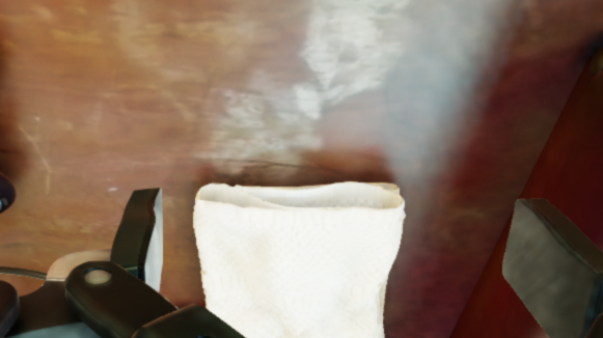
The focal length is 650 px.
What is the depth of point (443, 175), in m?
0.381
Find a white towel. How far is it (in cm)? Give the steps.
Location: (324, 282)
Edge pixels: (200, 261), (390, 269)
Apparent size = √((390 − 200)² + (269 − 261)²) = 190 px
Physical size ≈ 11.3 cm
Distance from the camera = focal length × physical size ÷ apparent size = 650 × 11.3 ÷ 190 = 38.7 cm
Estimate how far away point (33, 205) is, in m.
0.402
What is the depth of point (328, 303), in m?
0.401
